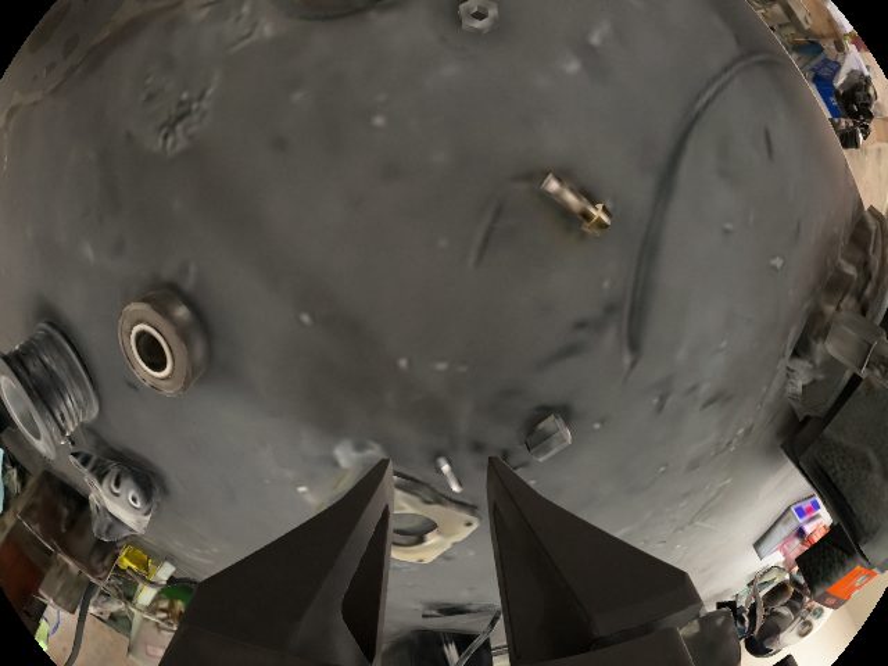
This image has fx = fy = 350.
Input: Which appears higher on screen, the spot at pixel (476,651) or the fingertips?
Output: The fingertips.
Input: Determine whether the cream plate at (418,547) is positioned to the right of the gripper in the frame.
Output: No.
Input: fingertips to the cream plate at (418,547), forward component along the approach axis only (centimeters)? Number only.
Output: 1.0
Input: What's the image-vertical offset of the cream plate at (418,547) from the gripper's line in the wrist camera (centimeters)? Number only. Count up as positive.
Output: -5.8
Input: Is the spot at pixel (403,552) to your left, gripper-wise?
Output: Yes.
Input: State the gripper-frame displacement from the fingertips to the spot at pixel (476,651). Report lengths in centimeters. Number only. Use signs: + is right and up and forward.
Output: [+2.8, -23.1, +1.5]
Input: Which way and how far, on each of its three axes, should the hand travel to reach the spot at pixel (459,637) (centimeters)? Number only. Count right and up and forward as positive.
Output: [+1.5, -22.3, +2.7]
